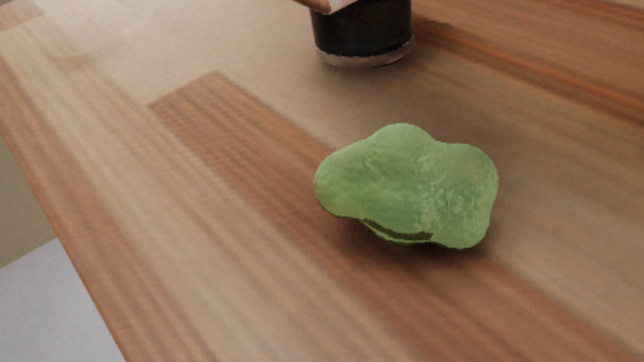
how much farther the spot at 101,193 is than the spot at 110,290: 3 centimeters
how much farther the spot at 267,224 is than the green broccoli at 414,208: 3 centimeters
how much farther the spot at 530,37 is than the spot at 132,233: 4 centimeters
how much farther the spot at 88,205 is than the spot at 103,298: 3 centimeters
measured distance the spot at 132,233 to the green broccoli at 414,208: 8 centimeters
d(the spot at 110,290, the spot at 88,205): 4 centimeters
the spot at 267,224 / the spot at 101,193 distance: 6 centimeters
